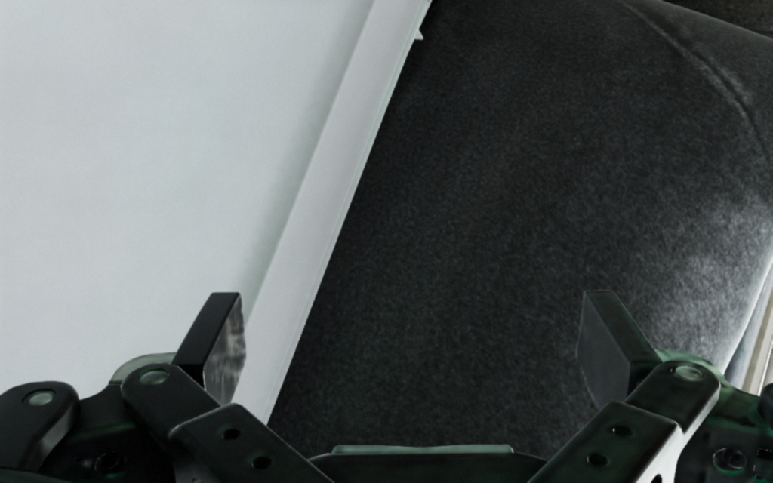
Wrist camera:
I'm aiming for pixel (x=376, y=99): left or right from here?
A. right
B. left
B. left
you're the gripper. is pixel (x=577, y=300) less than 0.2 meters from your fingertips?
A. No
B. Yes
A. No
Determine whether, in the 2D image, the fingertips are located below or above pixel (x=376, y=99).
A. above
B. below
B. below
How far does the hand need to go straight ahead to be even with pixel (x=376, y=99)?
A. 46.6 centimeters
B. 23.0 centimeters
B. 23.0 centimeters
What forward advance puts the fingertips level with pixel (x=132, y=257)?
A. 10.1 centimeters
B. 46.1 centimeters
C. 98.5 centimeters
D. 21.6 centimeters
A. 10.1 centimeters
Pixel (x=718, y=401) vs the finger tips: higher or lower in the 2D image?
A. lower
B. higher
A. lower
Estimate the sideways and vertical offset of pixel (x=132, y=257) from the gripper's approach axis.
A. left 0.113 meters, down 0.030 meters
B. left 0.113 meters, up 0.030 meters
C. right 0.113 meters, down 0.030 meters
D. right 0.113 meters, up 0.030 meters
A. left 0.113 meters, down 0.030 meters
